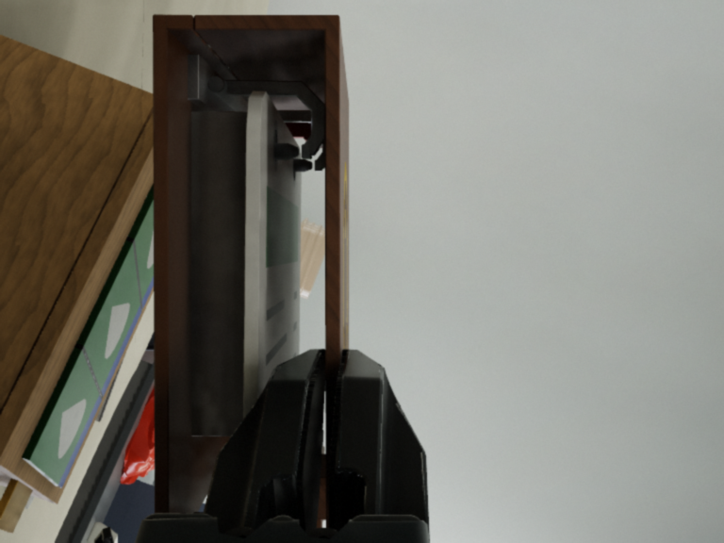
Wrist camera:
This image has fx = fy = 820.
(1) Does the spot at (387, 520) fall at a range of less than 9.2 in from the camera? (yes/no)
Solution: Yes
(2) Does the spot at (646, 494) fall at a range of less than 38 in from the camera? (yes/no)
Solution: No
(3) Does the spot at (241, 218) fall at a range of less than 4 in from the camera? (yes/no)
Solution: No
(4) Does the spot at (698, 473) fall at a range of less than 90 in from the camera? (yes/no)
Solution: Yes
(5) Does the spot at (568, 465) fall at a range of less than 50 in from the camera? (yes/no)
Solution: No
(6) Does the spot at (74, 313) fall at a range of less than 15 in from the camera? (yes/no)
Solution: Yes
